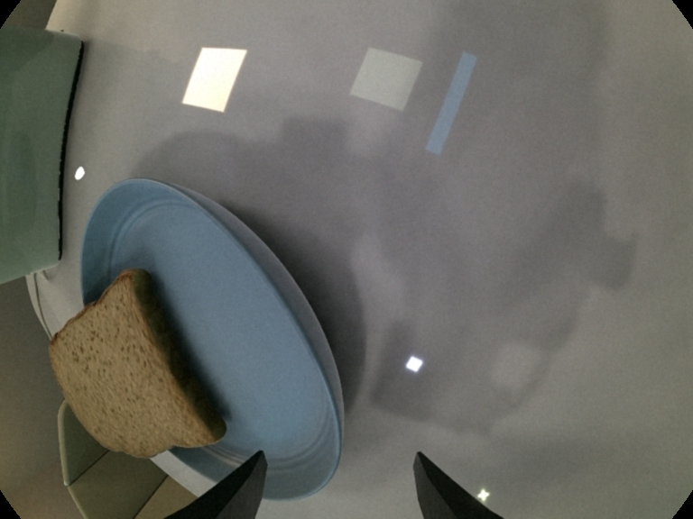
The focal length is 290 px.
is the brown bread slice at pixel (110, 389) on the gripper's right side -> No
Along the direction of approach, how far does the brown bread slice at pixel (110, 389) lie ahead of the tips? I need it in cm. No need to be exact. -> 4 cm or so.
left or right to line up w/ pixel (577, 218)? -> Right, no doubt.
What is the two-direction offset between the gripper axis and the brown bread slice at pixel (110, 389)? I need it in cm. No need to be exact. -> It's 16 cm to the left and 3 cm down.
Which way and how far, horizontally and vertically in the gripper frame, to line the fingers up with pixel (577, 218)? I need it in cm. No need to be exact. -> The in-plane displacement from the gripper axis to pixel (577, 218) amounts to 9 cm to the right and 9 cm up.
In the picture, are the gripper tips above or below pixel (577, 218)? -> In the picture, the gripper tips are below pixel (577, 218).
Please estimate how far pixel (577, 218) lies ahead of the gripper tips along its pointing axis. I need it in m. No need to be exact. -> About 0.02 m along the axis.
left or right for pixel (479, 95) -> It's right for pixel (479, 95).
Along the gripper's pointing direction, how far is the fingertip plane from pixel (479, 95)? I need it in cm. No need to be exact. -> That'd be 4 cm.
